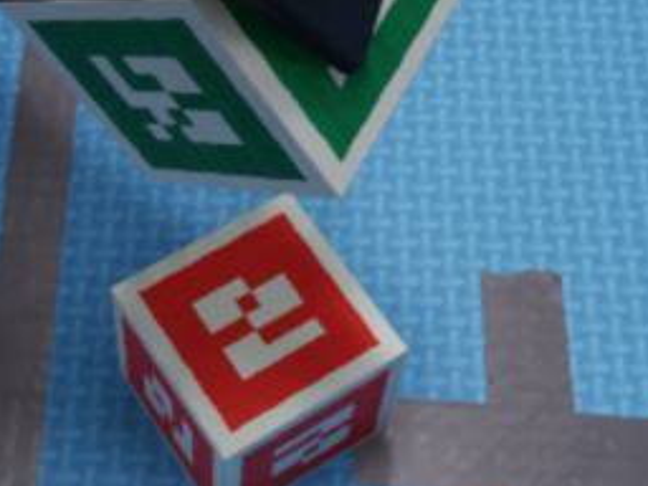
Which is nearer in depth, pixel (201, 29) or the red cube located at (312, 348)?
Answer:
Pixel (201, 29).
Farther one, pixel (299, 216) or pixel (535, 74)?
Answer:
Pixel (535, 74).
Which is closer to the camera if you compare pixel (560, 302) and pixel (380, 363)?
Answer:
Pixel (380, 363).
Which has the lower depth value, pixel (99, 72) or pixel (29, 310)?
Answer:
Pixel (99, 72).
